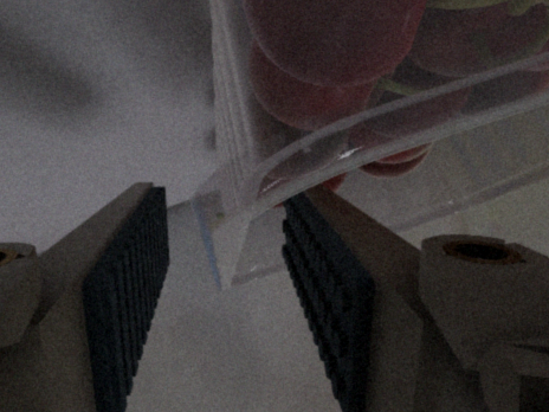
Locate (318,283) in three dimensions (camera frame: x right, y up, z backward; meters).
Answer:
(0.006, -0.012, -0.069)

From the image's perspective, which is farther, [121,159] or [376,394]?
[121,159]

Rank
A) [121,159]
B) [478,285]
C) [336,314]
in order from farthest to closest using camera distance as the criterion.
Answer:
1. [121,159]
2. [336,314]
3. [478,285]

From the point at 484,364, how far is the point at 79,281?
0.127 feet

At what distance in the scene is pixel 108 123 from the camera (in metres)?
0.120

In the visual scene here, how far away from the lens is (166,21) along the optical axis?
0.297 ft

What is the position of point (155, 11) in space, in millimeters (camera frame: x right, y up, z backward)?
(-24, 39, -86)

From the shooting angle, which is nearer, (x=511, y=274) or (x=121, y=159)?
(x=511, y=274)

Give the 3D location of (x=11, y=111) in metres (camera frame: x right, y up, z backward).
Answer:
(-0.062, 0.023, -0.097)

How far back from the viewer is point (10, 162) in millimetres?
118

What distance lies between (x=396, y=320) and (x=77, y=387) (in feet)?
0.112

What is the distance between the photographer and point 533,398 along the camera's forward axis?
2.4 cm

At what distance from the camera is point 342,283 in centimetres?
5.6

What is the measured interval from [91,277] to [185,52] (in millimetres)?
71

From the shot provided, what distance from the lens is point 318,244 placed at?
0.222ft

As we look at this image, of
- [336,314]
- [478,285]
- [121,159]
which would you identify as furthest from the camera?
[121,159]

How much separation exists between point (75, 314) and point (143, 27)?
66 mm

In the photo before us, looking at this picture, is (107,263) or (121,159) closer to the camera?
(107,263)

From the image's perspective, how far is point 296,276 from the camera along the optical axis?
86 mm

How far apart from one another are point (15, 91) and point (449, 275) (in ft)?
0.308

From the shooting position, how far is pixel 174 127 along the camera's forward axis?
13.9 centimetres

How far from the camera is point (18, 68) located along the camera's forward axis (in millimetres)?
84

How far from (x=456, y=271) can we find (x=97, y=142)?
116mm
